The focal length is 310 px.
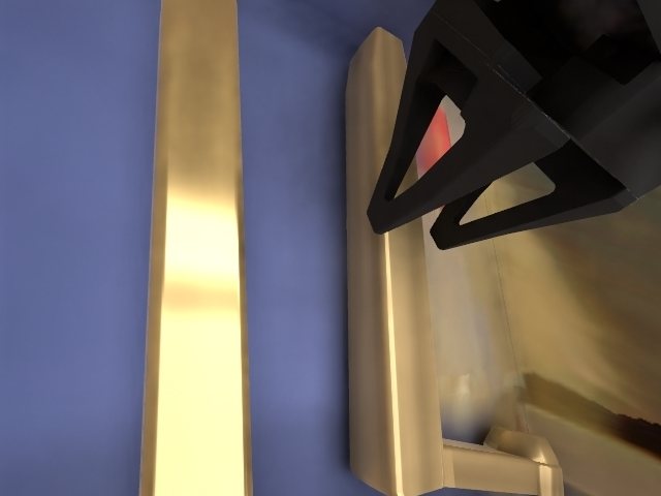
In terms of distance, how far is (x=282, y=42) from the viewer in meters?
0.208

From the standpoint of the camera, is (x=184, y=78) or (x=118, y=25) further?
(x=118, y=25)

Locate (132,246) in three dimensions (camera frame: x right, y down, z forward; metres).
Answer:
(-0.084, -0.001, 0.134)

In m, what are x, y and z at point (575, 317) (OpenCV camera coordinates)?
(0.165, 0.047, 0.212)

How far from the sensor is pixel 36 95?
13.0cm

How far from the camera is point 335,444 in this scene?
6.12 inches

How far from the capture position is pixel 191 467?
9.5 centimetres

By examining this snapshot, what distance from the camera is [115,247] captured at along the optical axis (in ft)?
0.428

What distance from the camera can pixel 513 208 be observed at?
0.475 feet

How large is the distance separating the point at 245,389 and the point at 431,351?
0.092m

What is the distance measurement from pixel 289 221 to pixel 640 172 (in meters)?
0.148

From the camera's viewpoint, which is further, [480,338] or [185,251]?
[480,338]

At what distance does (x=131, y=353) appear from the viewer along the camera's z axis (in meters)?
0.124

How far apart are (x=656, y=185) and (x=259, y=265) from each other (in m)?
0.169

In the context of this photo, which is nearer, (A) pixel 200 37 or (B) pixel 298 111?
(A) pixel 200 37

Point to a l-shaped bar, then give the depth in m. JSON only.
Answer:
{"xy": [407, 375], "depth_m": 0.144}

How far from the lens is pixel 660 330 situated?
177 millimetres

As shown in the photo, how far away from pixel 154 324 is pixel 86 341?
0.135ft
